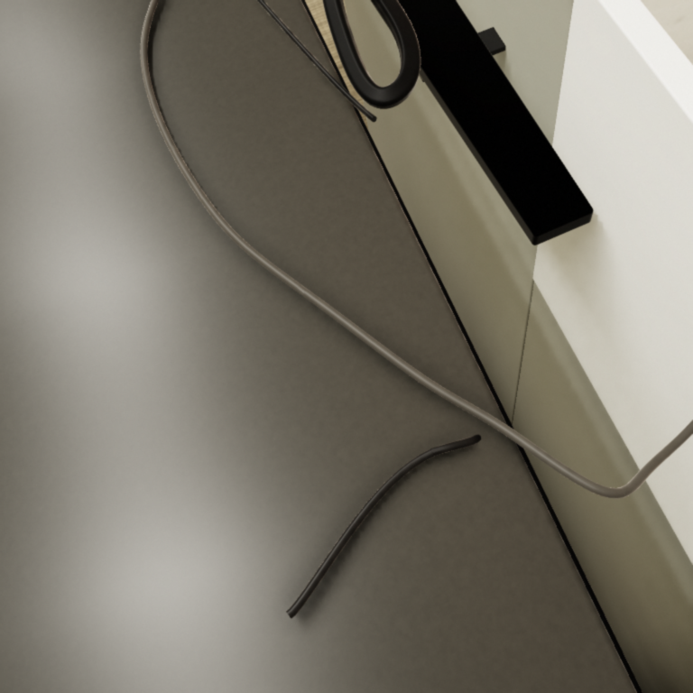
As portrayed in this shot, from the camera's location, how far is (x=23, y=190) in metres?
0.36

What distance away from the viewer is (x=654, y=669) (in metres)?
0.72

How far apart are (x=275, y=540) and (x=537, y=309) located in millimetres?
427

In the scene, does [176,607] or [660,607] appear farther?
[660,607]

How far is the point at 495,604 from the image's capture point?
0.25m

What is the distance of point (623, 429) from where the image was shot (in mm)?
516

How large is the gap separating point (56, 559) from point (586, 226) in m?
0.34

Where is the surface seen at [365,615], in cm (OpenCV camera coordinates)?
(0.7, 9.3, 25.2)

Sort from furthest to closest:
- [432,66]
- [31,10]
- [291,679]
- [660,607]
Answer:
[660,607] → [432,66] → [31,10] → [291,679]

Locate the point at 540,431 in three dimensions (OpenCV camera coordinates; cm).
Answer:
(21.3, 9.4, 80.5)

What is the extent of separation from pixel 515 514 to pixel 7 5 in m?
0.39

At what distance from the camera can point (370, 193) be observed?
0.33 m

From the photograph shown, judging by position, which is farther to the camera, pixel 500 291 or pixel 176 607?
pixel 500 291

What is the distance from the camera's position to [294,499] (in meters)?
0.27

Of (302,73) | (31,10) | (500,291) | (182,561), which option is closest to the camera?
(182,561)

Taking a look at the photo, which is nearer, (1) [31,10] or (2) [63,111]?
(2) [63,111]

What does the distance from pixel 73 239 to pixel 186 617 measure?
18.0 centimetres

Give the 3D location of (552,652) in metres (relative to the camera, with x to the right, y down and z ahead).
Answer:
(0.067, 0.100, 0.239)

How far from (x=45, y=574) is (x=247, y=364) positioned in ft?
0.36

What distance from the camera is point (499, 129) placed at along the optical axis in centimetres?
43.3

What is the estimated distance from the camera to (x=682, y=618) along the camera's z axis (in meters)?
0.57

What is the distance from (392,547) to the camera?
0.855 ft

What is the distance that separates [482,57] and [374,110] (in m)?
0.62
